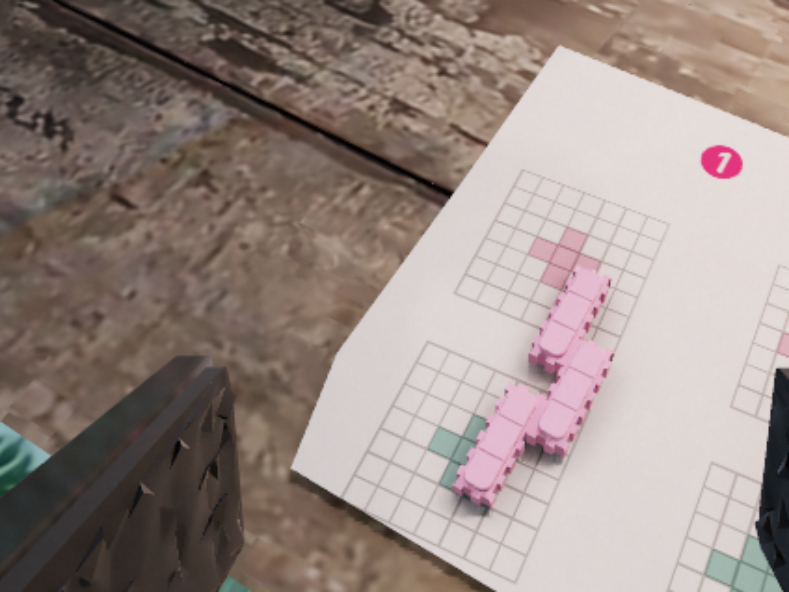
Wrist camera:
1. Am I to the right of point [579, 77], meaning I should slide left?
No.
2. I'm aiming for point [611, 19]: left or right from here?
Right.
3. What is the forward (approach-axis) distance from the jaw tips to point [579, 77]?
Approx. 11.7 cm.
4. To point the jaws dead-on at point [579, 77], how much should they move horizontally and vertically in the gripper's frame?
Right 1.8 cm, then up 3.8 cm.
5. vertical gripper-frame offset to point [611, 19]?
Up 5.2 cm.
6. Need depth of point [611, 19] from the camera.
Approx. 20.7 cm.
